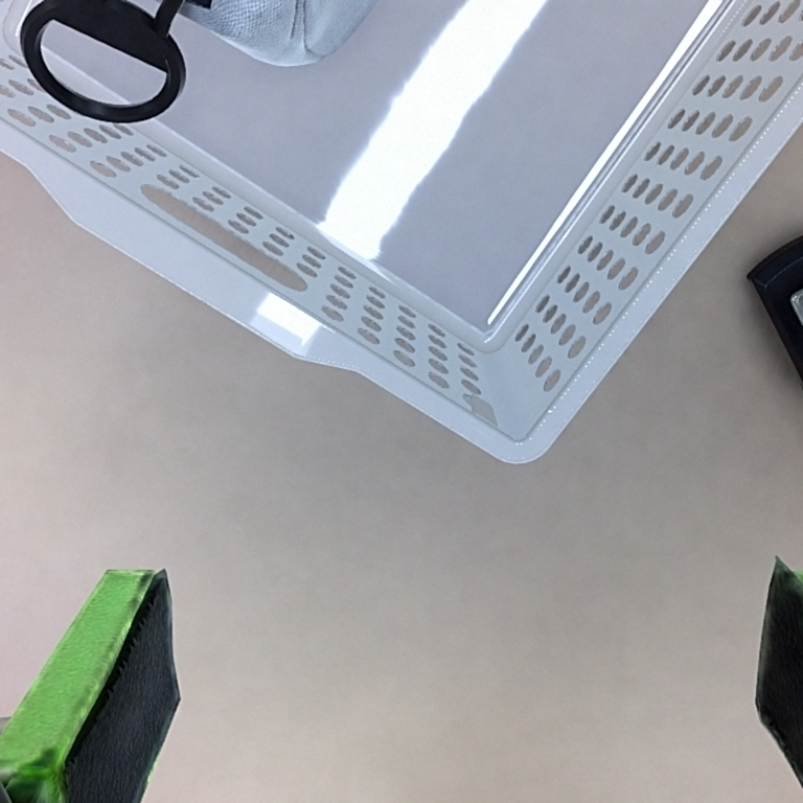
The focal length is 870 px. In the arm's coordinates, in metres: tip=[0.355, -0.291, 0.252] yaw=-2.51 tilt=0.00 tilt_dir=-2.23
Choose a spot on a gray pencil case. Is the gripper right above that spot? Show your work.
Gray pencil case: pixel (297, 39)
Going straight down, the gripper lands at: (425, 303)
Offset right in the picture ≈ -0.037 m
Offset up in the picture ≈ 0.083 m
Picture right, in the arm's axes = (cos(yaw), sin(yaw)) = (cos(-2.51), sin(-2.51)) = (-0.807, -0.590)
Picture up, in the arm's axes = (-sin(yaw), cos(yaw)) = (0.590, -0.807)
Move = offset right * picture right + offset up * picture up = -0.037 * (-0.807, -0.590) + 0.083 * (0.590, -0.807) = (0.079, -0.045) m
New position = tip + move = (0.355, -0.291) + (0.079, -0.045) = (0.434, -0.336) m
Length of the move = sqrt(0.079^2 + (-0.045)^2) = 0.091 m
Lined up (within 0.02 m)? 0.091 >= 0.02, so no
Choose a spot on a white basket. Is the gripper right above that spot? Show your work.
White basket: pixel (464, 224)
Going straight down, the gripper lands at: (425, 303)
Offset right in the picture ≈ 0.014 m
Offset up in the picture ≈ 0.027 m
Picture right, in the arm's axes = (cos(yaw), sin(yaw)) = (cos(-2.51), sin(-2.51)) = (-0.807, -0.590)
Picture up, in the arm's axes = (-sin(yaw), cos(yaw)) = (0.590, -0.807)
Move = offset right * picture right + offset up * picture up = 0.014 * (-0.807, -0.590) + 0.027 * (0.590, -0.807) = (0.005, -0.030) m
New position = tip + move = (0.355, -0.291) + (0.005, -0.030) = (0.360, -0.321) m
Length of the move = sqrt(0.005^2 + (-0.030)^2) = 0.030 m
Lined up (within 0.02 m)? 0.030 >= 0.02, so no
